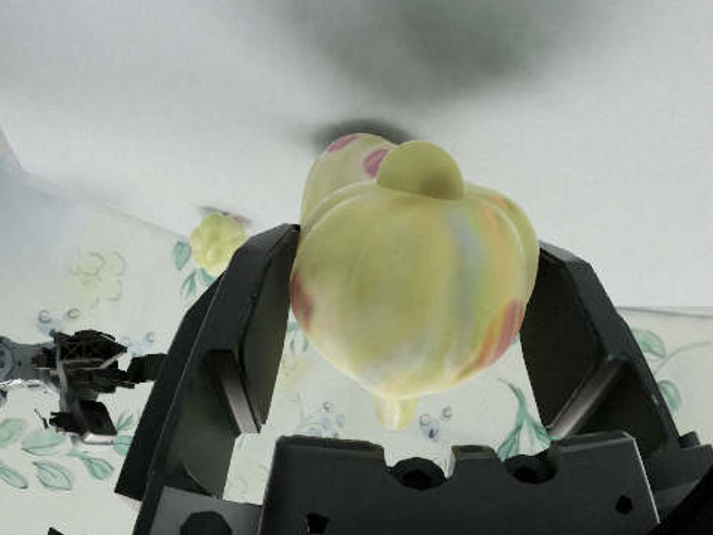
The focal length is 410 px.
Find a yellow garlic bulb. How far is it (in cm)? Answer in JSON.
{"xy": [458, 290], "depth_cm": 7.4}
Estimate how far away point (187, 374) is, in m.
0.055
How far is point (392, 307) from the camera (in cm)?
7.3
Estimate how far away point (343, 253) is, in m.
0.081
